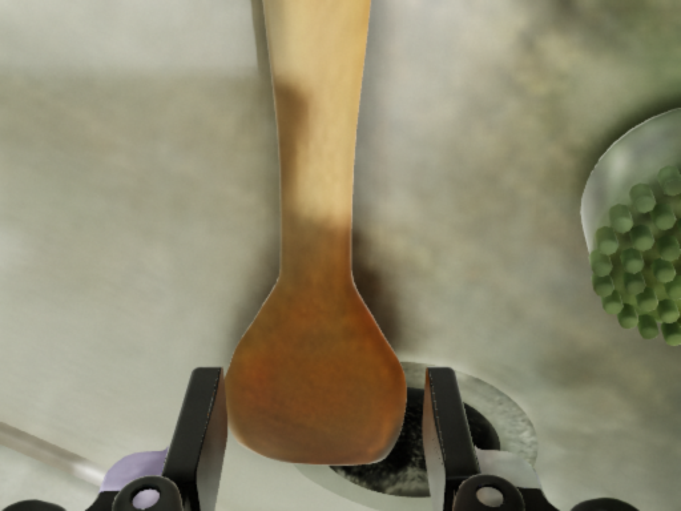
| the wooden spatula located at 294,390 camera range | 26.5 centimeters |
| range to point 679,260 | 18.1 centimeters |
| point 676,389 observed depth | 26.0 centimeters |
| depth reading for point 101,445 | 33.0 centimeters |
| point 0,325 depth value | 28.3 centimeters |
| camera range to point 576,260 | 22.5 centimeters |
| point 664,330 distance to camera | 19.5 centimeters |
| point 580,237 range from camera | 21.9 centimeters |
